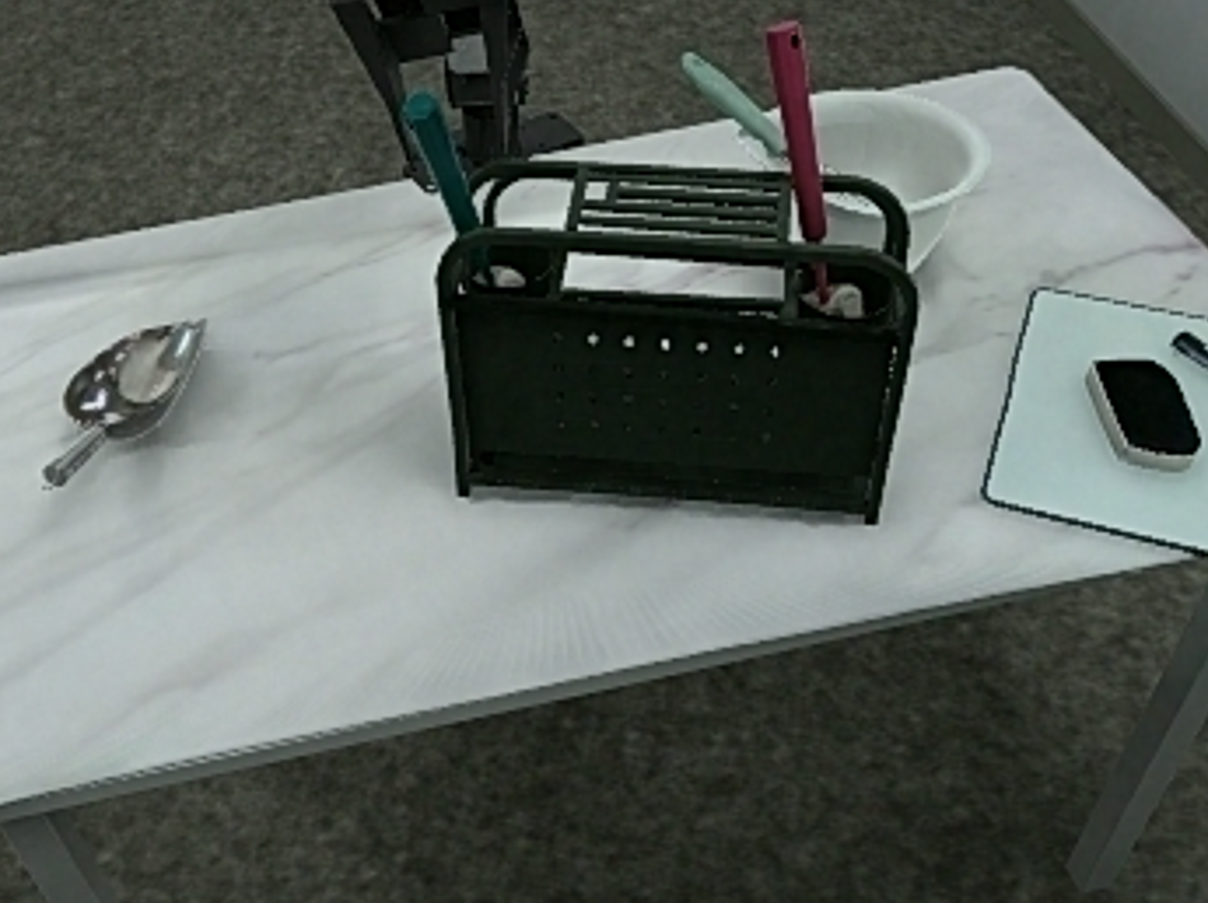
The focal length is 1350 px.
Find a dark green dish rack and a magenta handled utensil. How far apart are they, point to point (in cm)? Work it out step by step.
Dark green dish rack: at (842, 421), depth ≈ 103.8 cm
Magenta handled utensil: at (800, 141), depth ≈ 94.4 cm
Difference across the image ≈ 19.1 cm
Depth difference = 103.8 − 94.4 = 9.4 cm
Total distance = √(difference across the image² + depth difference²) = √(19.1² + 9.4²) = 21.3 cm
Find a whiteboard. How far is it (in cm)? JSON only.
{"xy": [1066, 470], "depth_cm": 112.0}
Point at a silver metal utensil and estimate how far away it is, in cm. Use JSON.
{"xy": [131, 397], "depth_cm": 127.2}
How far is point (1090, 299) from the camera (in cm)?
126.0
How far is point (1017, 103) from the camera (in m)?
1.495
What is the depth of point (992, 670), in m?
1.859
